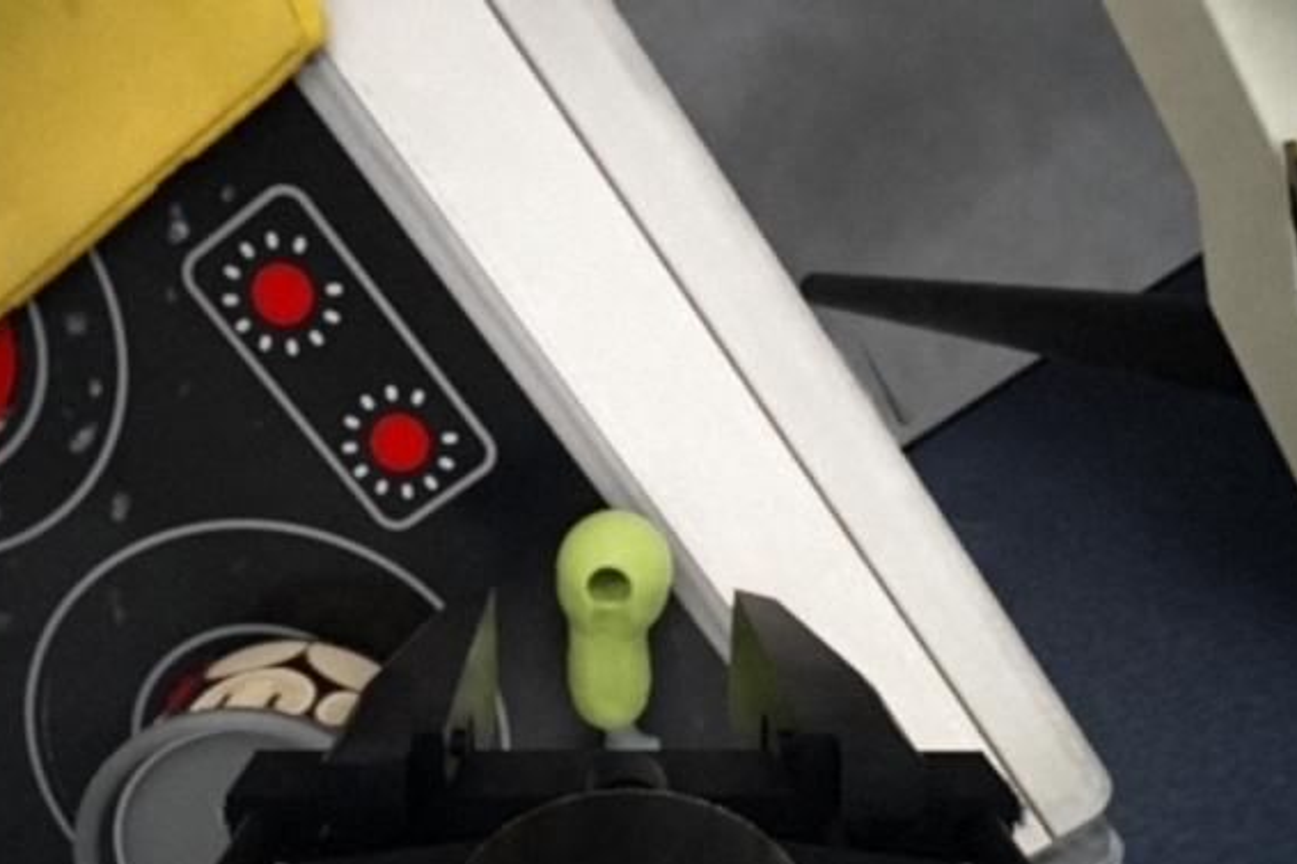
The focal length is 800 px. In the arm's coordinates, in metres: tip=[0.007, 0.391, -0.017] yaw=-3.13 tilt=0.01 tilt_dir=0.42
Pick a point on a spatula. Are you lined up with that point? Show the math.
Spatula: pixel (601, 564)
Spot straight below the gripper: (612, 628)
Gap right in the image ≈ -0.002 m
Gap up in the image ≈ 0.015 m
Image right, in the arm's axes = (cos(yaw), sin(yaw)) = (cos(-3.13), sin(-3.13)) = (-1.000, -0.012)
Image up, in the arm's axes = (-sin(yaw), cos(yaw)) = (0.012, -1.000)
Move = gap right × image right + gap up × image up = -0.002 × (-1.000, -0.012) + 0.015 × (0.012, -1.000) = (0.002, -0.015) m
New position = tip + move = (0.007, 0.391) + (0.002, -0.015) = (0.009, 0.376) m
Length of the move = √(0.002² + (-0.015)²) = 0.015 m
Lined up (within 0.02 m)? 0.015 < 0.02, so yes
